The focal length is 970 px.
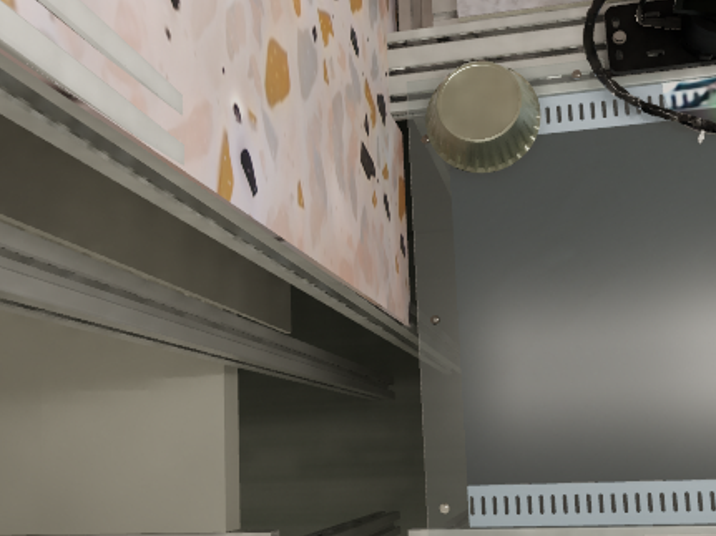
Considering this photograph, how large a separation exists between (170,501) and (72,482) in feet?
0.378

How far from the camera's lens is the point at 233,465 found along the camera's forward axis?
102.8 cm

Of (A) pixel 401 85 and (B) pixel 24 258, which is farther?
(A) pixel 401 85

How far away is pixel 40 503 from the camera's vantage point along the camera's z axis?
103.8cm

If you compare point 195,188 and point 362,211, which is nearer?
point 195,188

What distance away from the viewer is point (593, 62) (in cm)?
95.1

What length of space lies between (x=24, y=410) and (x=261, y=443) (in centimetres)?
75.9

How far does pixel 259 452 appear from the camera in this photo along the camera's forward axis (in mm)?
1776

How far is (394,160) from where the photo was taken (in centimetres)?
103.6

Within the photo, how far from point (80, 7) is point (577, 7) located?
75.0 centimetres

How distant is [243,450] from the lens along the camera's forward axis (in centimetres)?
178.3

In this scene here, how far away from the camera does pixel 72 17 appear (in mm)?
364

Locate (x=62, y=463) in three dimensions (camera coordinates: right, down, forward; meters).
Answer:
(-0.320, 0.212, 1.041)

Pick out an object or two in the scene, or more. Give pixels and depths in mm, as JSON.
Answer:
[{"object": "fluted round container", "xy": [465, 123], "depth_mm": 957}]

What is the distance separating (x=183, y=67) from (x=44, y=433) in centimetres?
69.2

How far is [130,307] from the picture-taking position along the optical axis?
2.290 feet

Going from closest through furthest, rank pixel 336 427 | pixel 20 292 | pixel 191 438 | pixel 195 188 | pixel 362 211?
pixel 195 188, pixel 20 292, pixel 362 211, pixel 191 438, pixel 336 427

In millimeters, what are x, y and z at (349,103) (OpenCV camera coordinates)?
(-7, -141, 839)
